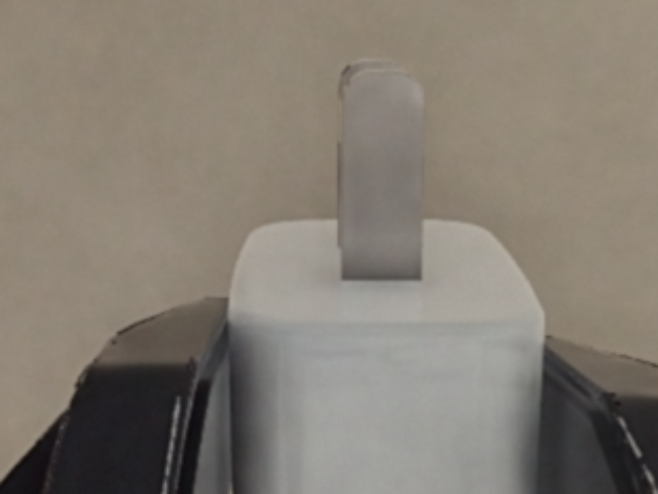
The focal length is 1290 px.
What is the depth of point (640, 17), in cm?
16.1
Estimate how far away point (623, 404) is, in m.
0.079
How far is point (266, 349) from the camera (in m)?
0.088
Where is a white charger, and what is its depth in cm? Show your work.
Position in the image: (361, 440)
Edges: (230, 435), (539, 435)
Apparent size = 539 − 230 = 309 px
Physical size ≈ 2.2 cm
Distance = focal length × physical size / apparent size = 1290 × 2.2 / 309 = 9.2 cm
